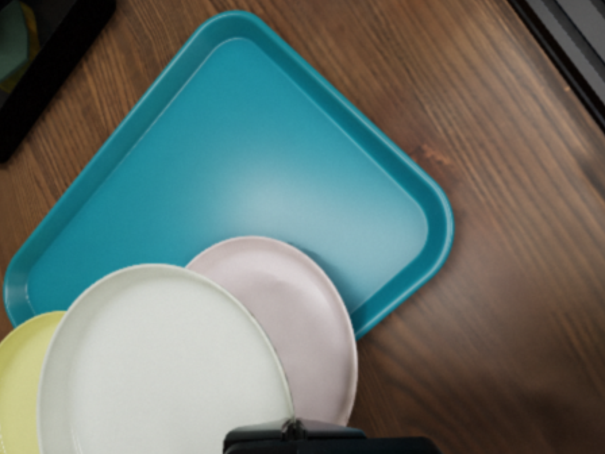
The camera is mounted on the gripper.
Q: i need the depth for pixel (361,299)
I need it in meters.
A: 0.274 meters
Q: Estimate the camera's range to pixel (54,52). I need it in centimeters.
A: 37.2 centimeters
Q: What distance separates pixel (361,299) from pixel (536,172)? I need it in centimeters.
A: 15.1 centimeters
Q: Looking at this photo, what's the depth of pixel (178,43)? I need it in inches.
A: 14.2 inches
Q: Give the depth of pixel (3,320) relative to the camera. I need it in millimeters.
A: 408 millimeters
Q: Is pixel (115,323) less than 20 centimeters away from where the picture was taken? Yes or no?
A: no
